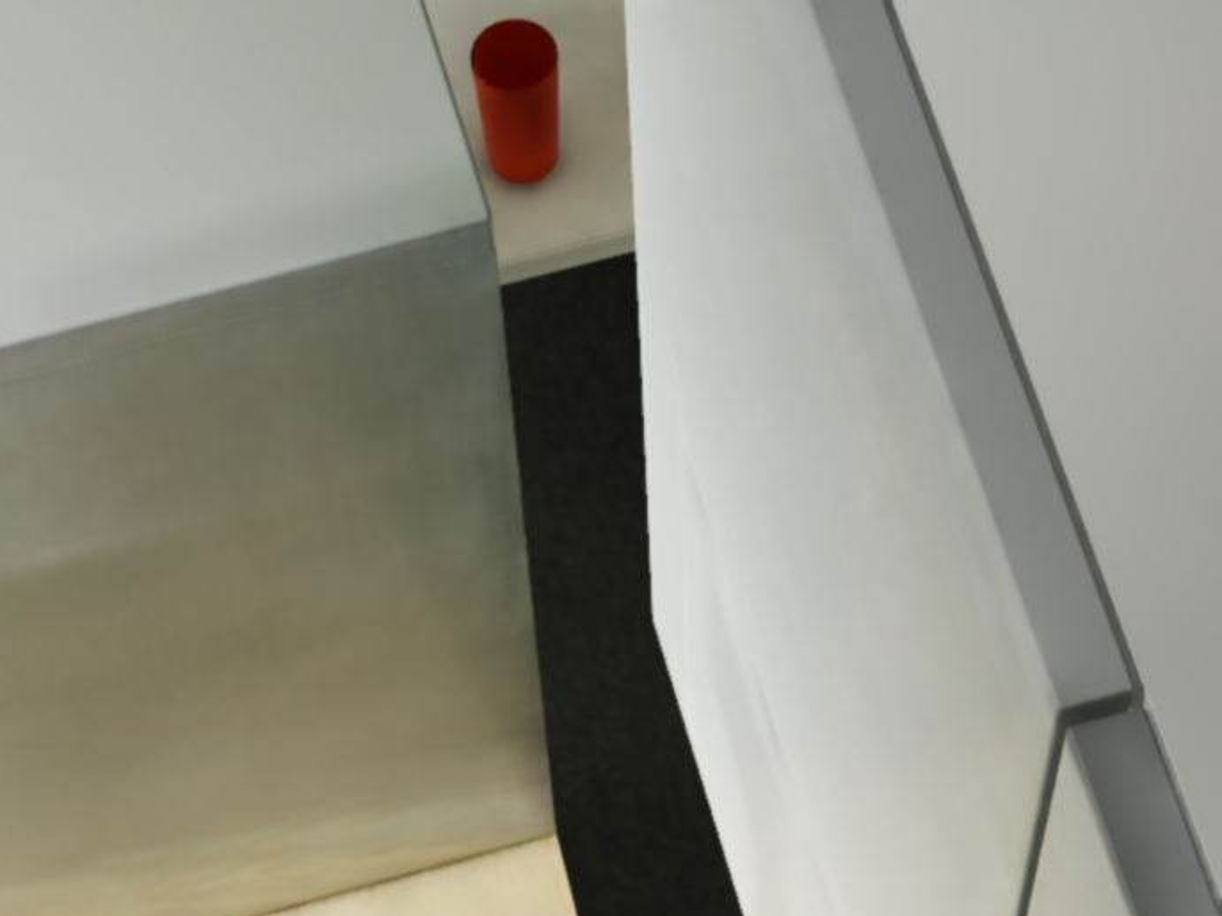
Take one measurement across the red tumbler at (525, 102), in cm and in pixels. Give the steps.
Physical size ≈ 5.2 cm
Opposite edges: (478, 102), (558, 102)
Size in the image = 558 − 478 = 80 px
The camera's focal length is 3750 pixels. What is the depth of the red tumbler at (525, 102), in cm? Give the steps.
Distance from the camera = focal length × physical size ÷ size in the image = 3750 × 5.2 ÷ 80 = 243.8 cm
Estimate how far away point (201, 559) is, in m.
1.678
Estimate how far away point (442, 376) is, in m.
1.589
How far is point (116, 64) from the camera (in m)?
1.522
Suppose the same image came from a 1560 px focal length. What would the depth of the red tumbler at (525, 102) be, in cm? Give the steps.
Distance from the camera = focal length × physical size ÷ size in the image = 1560 × 5.2 ÷ 80 = 101.4 cm
